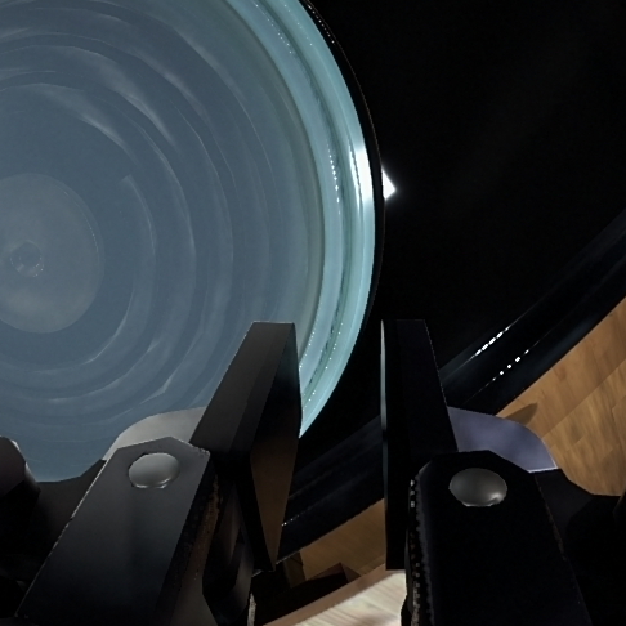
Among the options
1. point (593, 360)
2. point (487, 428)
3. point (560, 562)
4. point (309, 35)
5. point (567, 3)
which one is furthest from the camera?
point (593, 360)

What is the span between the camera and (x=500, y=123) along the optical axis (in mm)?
143

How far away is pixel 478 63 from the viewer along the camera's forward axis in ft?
0.437

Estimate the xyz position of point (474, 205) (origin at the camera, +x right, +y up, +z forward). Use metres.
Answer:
(0.060, 0.039, 0.154)

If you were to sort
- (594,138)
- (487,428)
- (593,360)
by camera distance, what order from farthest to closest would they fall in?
(593,360)
(594,138)
(487,428)

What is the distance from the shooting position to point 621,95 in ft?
0.482

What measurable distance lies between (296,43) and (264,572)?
619 mm

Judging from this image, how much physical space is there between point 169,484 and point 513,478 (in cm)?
3.0

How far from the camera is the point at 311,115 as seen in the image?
110 mm

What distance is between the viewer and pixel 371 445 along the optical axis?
0.185 m

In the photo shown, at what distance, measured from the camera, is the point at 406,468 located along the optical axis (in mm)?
44

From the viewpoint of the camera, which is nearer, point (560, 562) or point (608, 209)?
point (560, 562)

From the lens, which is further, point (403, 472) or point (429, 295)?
point (429, 295)

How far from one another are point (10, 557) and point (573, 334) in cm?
20.4

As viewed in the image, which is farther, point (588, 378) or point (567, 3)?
point (588, 378)

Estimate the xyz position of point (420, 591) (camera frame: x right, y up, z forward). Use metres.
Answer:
(0.007, -0.020, 0.027)

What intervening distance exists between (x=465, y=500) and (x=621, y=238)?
0.643ft

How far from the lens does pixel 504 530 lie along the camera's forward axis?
1.19 inches

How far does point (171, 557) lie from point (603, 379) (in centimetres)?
196.7

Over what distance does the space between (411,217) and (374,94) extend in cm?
4.5

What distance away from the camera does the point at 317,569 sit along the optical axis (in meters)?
1.630

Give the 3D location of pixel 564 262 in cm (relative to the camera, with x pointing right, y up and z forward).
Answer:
(10.9, 2.0, 17.3)

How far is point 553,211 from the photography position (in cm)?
16.2
